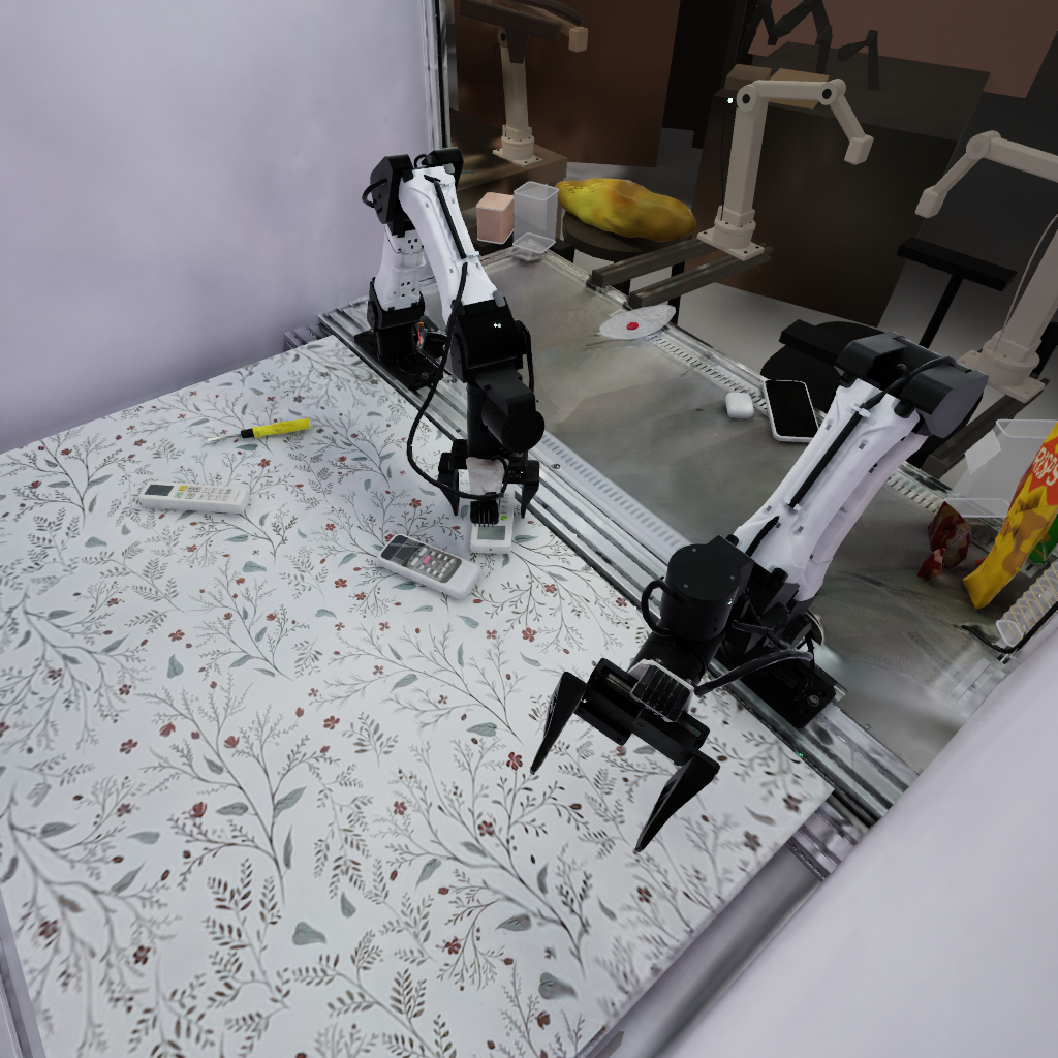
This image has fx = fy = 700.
What's the clear box at (530, 213)'s width?
Answer: 3.7 in
What's the depth of the pink box at (499, 218) in this frame?
Answer: 59.1 in
Distance between the slim white remote control at (190, 501) and the pink box at (499, 218) please
Answer: 36.1 in
Which is farther away in this picture, the phone at (787, 416) or the white remote control at (416, 554)?
Answer: the phone
